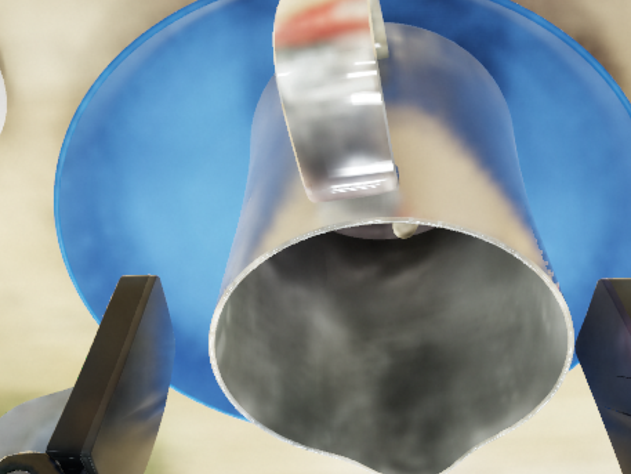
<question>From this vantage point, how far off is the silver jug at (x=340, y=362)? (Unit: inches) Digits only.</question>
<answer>6.1</answer>
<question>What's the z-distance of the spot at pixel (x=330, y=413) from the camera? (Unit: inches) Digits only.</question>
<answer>5.6</answer>
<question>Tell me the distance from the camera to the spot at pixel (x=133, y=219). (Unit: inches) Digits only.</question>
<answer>8.1</answer>
